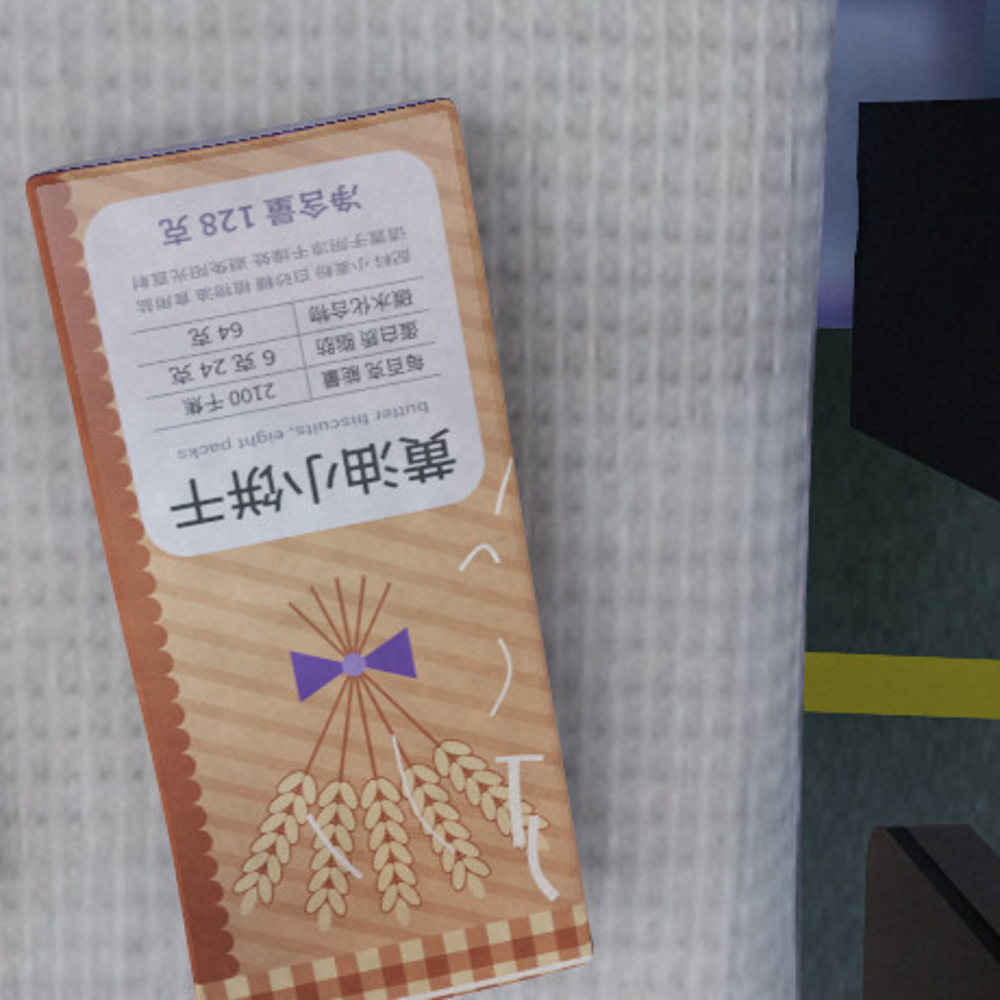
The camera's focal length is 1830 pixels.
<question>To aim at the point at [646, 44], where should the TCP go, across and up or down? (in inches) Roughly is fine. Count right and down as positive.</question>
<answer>[+3, -3]</answer>
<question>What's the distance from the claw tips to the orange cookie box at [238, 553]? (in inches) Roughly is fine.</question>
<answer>9</answer>
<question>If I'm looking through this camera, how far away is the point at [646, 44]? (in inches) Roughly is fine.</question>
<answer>17</answer>
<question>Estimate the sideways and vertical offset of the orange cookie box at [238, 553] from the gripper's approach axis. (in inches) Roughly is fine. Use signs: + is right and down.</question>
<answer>[-1, +1]</answer>
